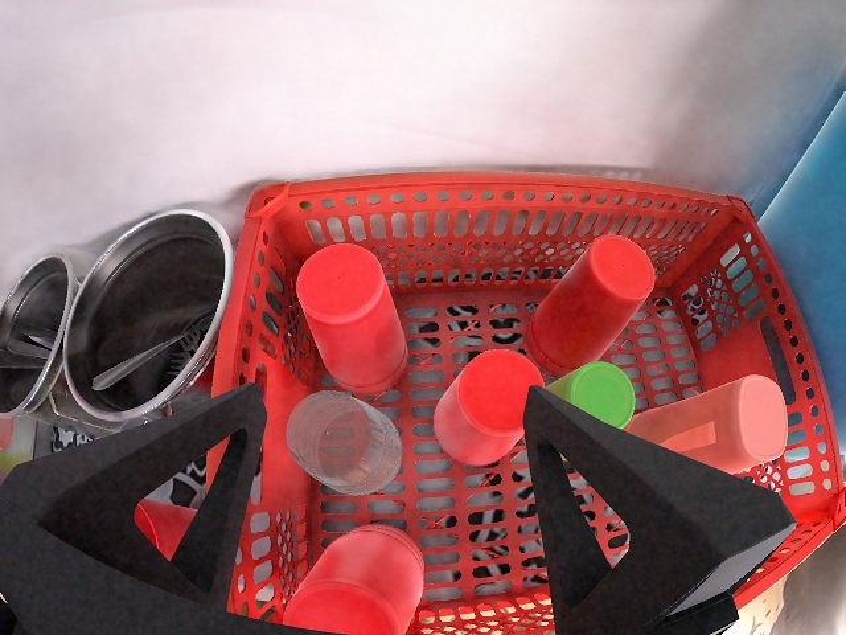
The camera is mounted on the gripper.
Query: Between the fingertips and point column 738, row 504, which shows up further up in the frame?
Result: The fingertips
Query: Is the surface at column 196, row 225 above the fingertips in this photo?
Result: Yep
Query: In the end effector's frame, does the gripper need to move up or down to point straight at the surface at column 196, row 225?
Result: up
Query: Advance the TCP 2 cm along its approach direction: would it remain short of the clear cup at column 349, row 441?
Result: Yep
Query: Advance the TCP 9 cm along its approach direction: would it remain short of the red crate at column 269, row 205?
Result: Yep
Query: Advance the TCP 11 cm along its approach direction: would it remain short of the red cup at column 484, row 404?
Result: Nope
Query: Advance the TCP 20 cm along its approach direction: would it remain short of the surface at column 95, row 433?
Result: Nope
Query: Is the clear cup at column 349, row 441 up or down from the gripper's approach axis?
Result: down
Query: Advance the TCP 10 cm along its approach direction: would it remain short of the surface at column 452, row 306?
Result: Yep
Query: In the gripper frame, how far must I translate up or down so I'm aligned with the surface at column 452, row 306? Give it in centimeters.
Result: 7.7 down
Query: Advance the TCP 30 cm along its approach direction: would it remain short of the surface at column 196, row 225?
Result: Nope
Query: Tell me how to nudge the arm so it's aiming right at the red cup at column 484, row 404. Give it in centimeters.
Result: 4.4 to the right, 6.4 down
